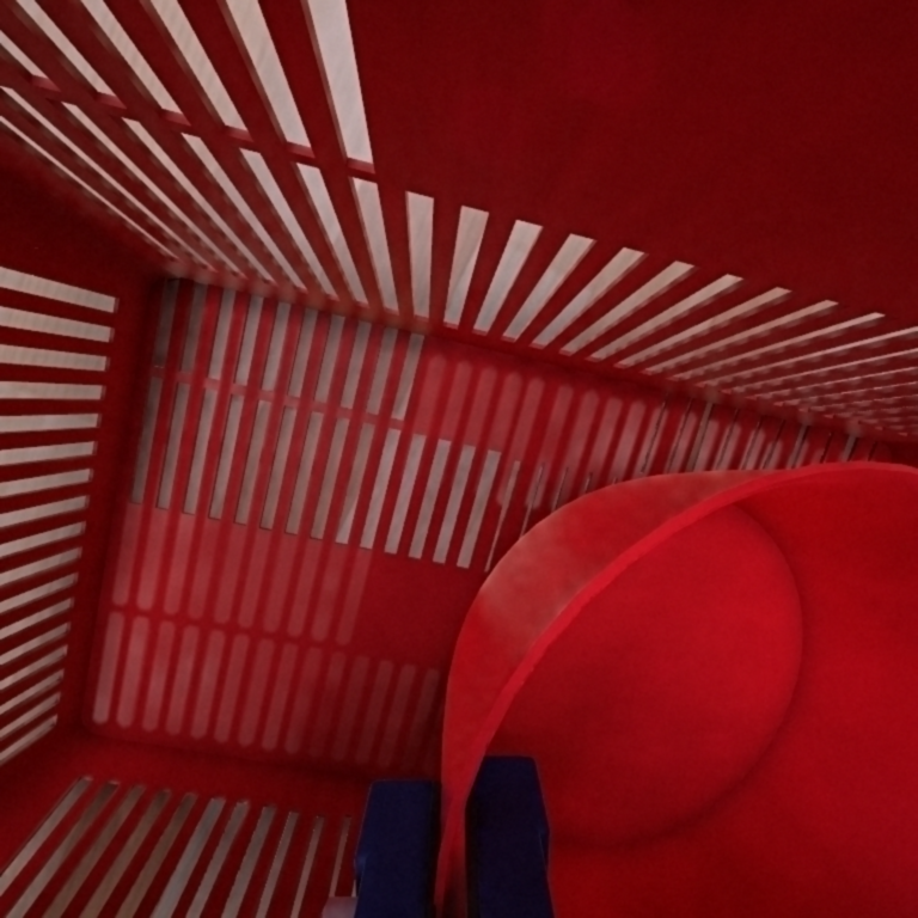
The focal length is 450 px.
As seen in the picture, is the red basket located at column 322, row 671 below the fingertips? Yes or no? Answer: No.
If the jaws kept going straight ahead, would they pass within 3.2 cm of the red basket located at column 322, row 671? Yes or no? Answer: no
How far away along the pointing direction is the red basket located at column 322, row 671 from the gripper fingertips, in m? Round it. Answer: Around 0.06 m to go.
